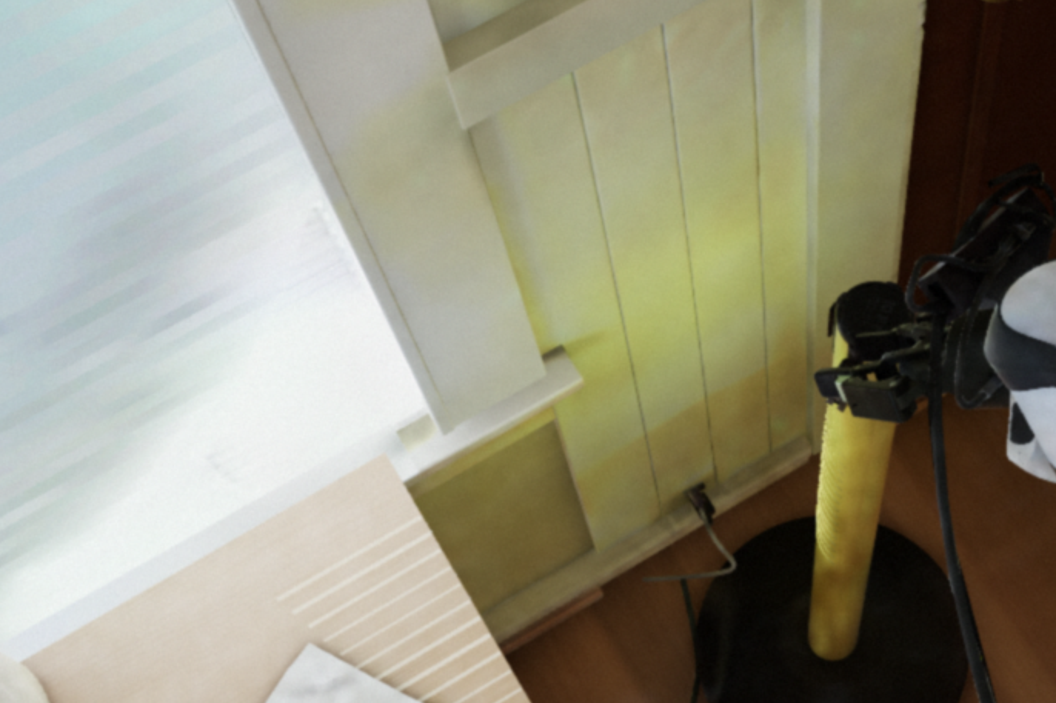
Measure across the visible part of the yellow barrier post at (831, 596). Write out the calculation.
Actual size ~ 33.0 cm
Endpoints: (746, 543), (965, 681)
Size in pixels = sqrt((965 - 746)**2 + (681 - 543)**2) = 259 px
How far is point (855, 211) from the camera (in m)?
1.967
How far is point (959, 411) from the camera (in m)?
2.588
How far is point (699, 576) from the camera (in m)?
2.409
